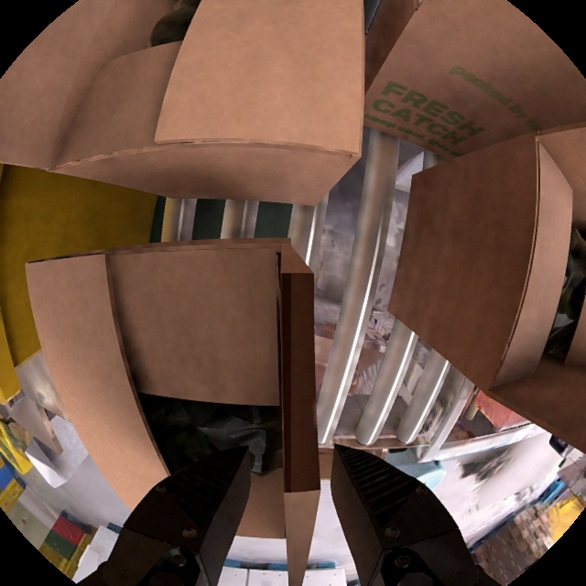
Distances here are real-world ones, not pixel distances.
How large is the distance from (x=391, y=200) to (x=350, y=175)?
0.584 meters

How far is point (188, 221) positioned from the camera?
184mm

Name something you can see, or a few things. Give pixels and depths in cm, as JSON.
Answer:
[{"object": "brown cardboard box", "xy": [140, 295], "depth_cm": 6.8}, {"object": "metal roller", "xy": [407, 338], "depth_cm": 20.2}]

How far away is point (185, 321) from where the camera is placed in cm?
7.1

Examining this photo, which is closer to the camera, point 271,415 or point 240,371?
point 240,371

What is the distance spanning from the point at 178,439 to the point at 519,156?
22.4 centimetres

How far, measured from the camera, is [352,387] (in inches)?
33.10

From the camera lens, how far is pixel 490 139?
0.106 metres

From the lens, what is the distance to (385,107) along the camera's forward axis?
12.5 cm

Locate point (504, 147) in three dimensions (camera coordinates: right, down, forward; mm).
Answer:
(97, -67, 71)

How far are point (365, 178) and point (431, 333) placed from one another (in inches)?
5.10

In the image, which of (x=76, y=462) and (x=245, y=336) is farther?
(x=76, y=462)

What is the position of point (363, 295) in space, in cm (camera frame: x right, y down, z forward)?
(5.6, 0.2, 19.2)

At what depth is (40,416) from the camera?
1.635ft

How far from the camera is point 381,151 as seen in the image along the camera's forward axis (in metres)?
0.167

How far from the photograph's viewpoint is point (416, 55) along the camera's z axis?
0.067 meters

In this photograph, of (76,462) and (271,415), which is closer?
(271,415)
